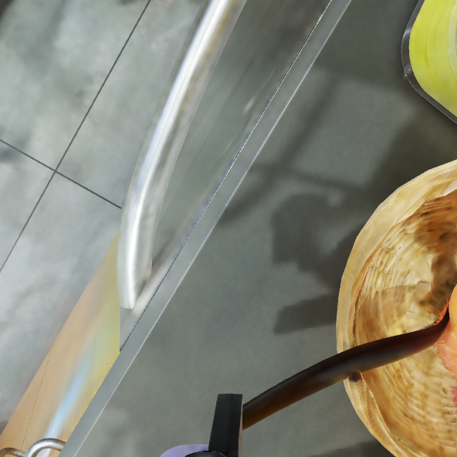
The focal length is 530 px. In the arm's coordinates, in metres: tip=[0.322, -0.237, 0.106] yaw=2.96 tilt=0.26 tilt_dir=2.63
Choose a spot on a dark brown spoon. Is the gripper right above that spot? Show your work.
Dark brown spoon: pixel (414, 345)
Where the gripper would land: (250, 285)
Offset right in the picture ≈ 0.071 m
Offset up in the picture ≈ -0.019 m
Picture right, in the arm's axes = (cos(yaw), sin(yaw)) = (cos(2.96), sin(2.96)) = (-0.984, 0.181)
Picture up, in the arm's axes = (-sin(yaw), cos(yaw)) = (-0.181, -0.984)
Move = offset right × picture right + offset up × picture up = 0.071 × (-0.984, 0.181) + (-0.019) × (-0.181, -0.984) = (-0.066, 0.032) m
Target = tip + move = (0.322, -0.237) + (-0.066, 0.032) = (0.256, -0.205) m
Length of the move = √((-0.066)² + 0.032²) = 0.073 m
Lined up (within 0.02 m)? 0.073 ≥ 0.02, so no
